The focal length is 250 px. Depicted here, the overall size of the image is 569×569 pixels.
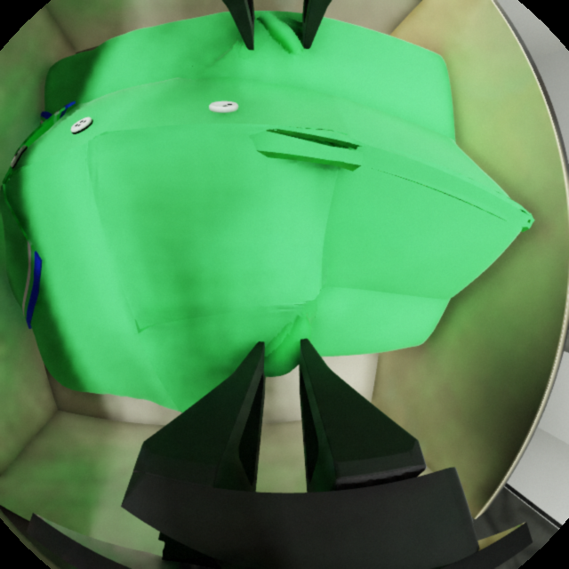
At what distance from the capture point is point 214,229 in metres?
0.09

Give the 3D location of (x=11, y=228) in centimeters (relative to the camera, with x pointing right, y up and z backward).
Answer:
(-15.2, 3.1, -7.9)

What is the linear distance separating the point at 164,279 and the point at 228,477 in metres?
0.07

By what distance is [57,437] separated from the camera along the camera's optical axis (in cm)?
12.6

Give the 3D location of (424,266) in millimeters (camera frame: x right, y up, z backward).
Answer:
(66, 9, -107)

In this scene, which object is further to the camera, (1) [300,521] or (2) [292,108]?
(2) [292,108]

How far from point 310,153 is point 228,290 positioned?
0.06 meters

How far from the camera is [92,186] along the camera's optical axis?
0.203 feet

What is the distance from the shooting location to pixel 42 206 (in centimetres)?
7.1

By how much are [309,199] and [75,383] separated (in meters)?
0.21

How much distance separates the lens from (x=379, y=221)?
0.09m

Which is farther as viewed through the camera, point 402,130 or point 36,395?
point 36,395

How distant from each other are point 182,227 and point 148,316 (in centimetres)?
4.6

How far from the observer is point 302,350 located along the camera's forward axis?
3.70 inches

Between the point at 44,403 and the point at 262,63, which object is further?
the point at 44,403

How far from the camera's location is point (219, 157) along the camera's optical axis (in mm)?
69

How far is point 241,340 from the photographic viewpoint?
0.11 metres
